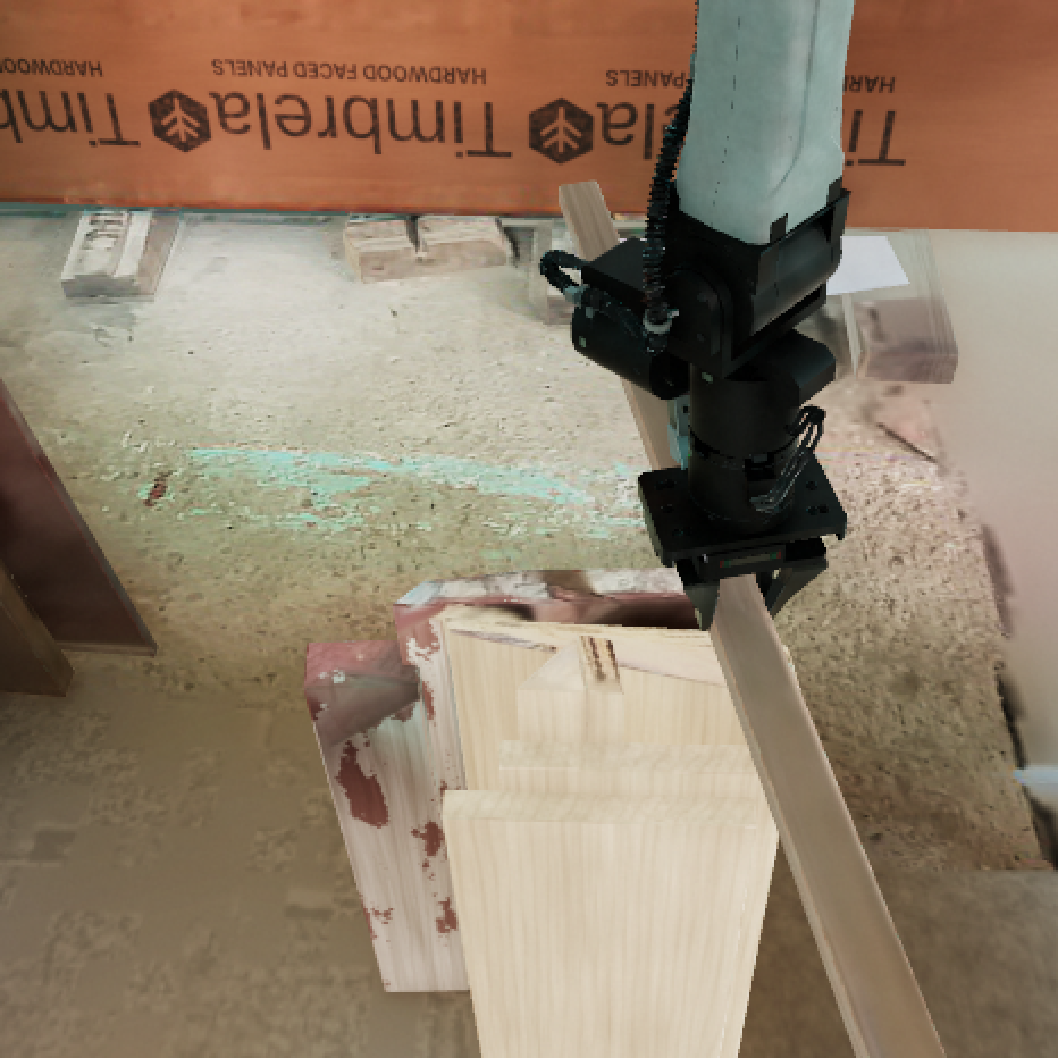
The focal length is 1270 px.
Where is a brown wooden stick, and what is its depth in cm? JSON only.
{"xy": [838, 879], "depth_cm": 61.9}
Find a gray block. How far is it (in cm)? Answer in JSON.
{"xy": [123, 259], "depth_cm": 206.6}
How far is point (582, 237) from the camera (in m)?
1.048
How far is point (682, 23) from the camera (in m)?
1.786
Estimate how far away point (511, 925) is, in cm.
86.7
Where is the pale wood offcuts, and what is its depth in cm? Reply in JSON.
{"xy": [616, 909], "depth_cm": 84.1}
